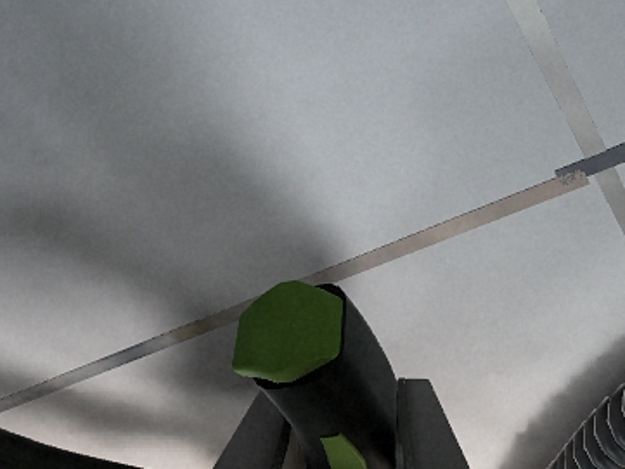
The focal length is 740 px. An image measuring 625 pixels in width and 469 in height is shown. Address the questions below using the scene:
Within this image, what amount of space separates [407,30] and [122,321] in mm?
71

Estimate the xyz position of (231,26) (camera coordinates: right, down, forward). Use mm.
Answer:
(-9, -22, 82)

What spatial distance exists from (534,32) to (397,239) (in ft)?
0.12

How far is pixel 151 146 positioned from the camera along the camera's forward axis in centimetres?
9.6

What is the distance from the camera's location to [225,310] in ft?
0.40

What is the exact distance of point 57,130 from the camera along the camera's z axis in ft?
0.31

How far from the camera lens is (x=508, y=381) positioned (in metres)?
0.14

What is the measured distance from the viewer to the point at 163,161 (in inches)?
3.84

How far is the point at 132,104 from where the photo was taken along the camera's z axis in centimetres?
9.1

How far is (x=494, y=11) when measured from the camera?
3.12 inches

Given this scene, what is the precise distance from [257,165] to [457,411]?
0.252ft

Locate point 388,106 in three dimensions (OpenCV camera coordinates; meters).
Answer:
(0.009, -0.015, 0.089)

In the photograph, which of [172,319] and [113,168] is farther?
[172,319]

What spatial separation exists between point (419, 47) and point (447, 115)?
0.034 feet

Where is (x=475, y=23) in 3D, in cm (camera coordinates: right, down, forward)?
(1.8, -2.3, 8.1)

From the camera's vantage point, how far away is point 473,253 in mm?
110

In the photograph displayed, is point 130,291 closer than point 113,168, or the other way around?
point 113,168

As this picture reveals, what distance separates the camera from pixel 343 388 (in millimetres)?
84

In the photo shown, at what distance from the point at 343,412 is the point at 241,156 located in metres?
0.04

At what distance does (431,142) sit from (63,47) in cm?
4.4
